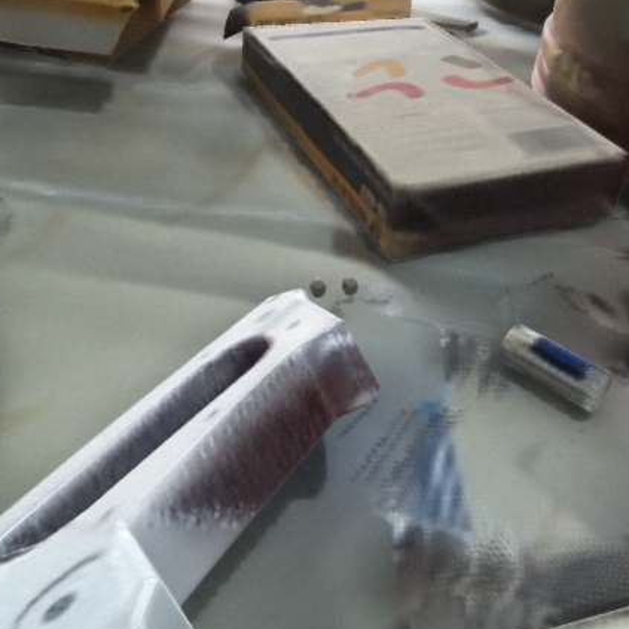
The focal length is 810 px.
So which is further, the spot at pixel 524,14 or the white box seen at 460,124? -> the spot at pixel 524,14
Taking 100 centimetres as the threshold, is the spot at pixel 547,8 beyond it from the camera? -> nope
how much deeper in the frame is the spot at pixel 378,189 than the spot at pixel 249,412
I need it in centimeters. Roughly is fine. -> 12 centimetres
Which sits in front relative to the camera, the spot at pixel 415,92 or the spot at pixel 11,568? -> the spot at pixel 11,568
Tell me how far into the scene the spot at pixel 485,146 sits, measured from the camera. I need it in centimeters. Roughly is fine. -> 32 centimetres
